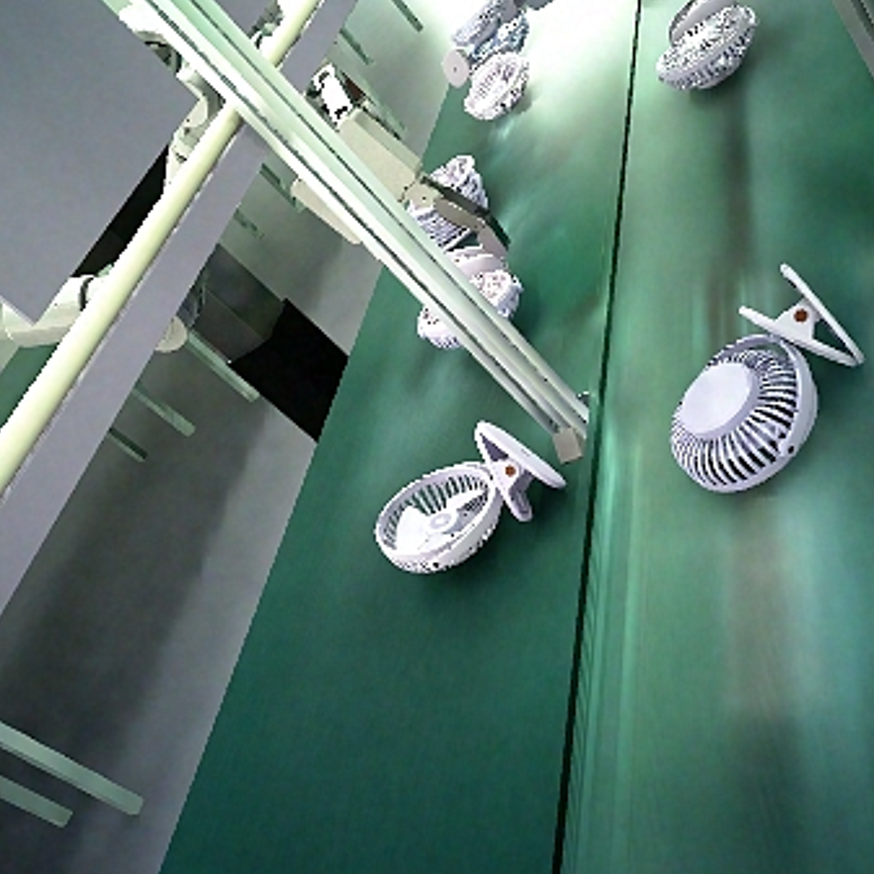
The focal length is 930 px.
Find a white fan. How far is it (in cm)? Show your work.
Position in the image: (740, 392)
Endpoints: (695, 481), (822, 306)
Size in pixels = sqrt((822 - 695)**2 + (481 - 306)**2) = 216 px
Actual size ~ 18.8 cm
Depth = focal length * actual size / size in pixels = 930 * 18.8 / 216 = 80.9 cm
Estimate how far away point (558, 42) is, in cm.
191.0
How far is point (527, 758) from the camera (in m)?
0.789
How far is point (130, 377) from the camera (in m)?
0.618
